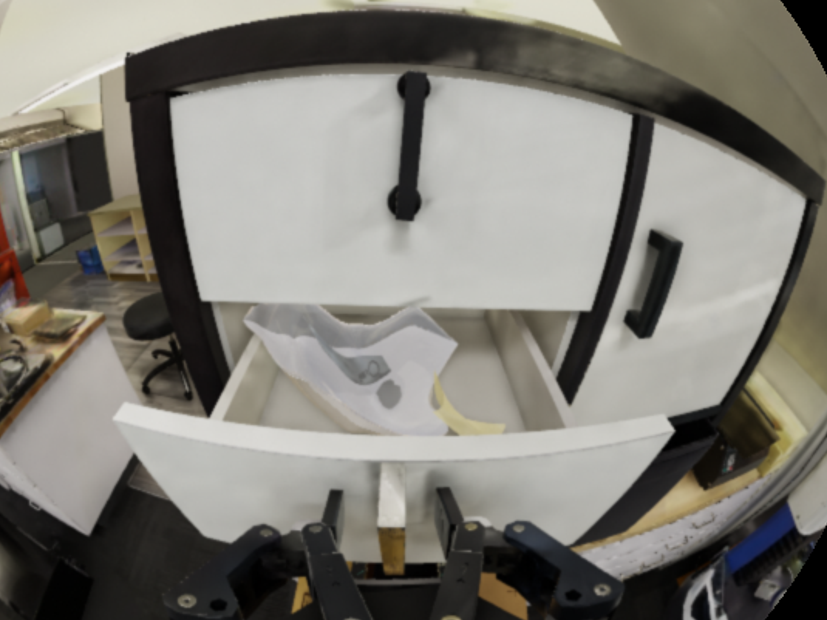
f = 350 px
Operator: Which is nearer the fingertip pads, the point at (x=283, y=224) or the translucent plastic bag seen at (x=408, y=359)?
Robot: In the comparison of the point at (x=283, y=224) and the translucent plastic bag seen at (x=408, y=359), the gripper's nearest is the point at (x=283, y=224).
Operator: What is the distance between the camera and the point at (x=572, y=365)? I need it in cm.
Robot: The distance between the lens and the point at (x=572, y=365) is 28.7 centimeters.
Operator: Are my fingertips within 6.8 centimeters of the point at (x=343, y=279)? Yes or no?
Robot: no
